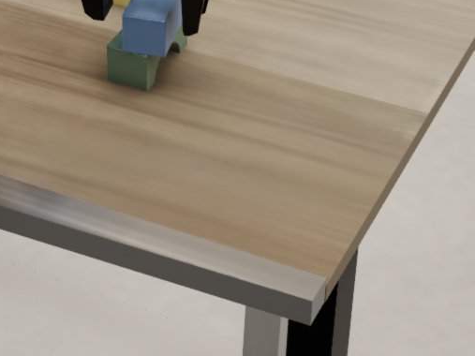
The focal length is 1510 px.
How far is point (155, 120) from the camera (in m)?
0.952
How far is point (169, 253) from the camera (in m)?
0.841
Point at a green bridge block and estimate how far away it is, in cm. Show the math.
Pixel: (126, 65)
Edge pixels: (106, 52), (157, 67)
Span in the image = sqrt((157 - 106)^2 + (67 - 52)^2) = 53 px
True span: about 3.4 cm
Distance = focal length * true span / span in the image = 1510 * 3.4 / 53 = 96.9 cm
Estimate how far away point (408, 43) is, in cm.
101.9
